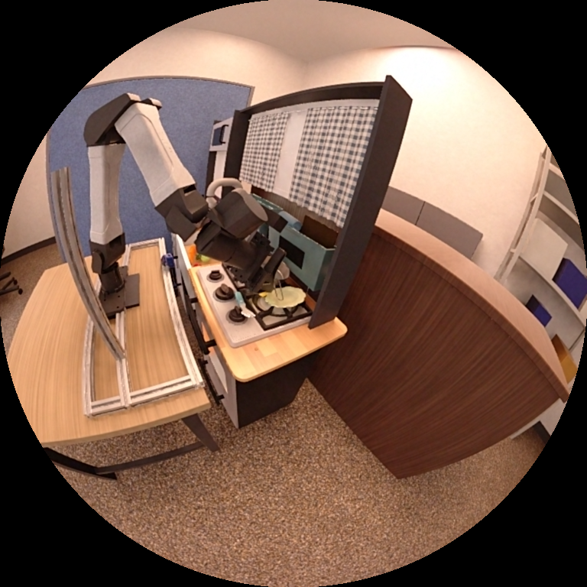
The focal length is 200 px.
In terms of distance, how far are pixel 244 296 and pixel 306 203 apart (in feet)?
0.904

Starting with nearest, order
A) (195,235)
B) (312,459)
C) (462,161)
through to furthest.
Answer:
(312,459)
(195,235)
(462,161)

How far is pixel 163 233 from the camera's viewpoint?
1.045m

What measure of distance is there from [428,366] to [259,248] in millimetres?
511

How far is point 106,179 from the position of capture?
21.0 centimetres

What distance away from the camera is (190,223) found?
0.842 ft

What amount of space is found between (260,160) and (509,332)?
2.812ft

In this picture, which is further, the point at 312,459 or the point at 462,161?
the point at 462,161

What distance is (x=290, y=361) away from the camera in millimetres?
379

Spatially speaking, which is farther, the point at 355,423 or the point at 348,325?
the point at 355,423

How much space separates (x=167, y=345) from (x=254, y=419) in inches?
20.78

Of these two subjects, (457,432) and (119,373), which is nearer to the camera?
(119,373)

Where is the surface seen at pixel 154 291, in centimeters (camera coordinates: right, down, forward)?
(-35.5, -0.5, 43.6)

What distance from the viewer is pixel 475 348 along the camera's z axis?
0.322m

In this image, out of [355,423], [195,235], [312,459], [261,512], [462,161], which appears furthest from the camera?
[462,161]

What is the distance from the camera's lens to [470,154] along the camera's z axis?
0.888 m

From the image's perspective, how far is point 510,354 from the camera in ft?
0.801

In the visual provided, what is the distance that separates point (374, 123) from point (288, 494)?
1025 millimetres

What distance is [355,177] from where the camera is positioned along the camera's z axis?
0.340m

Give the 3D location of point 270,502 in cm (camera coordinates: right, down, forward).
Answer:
(-7.9, 73.7, 43.9)

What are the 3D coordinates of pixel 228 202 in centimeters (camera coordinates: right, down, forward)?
(-9.3, -13.0, 26.1)

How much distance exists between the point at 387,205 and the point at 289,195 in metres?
1.069

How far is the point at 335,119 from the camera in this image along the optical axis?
0.324m
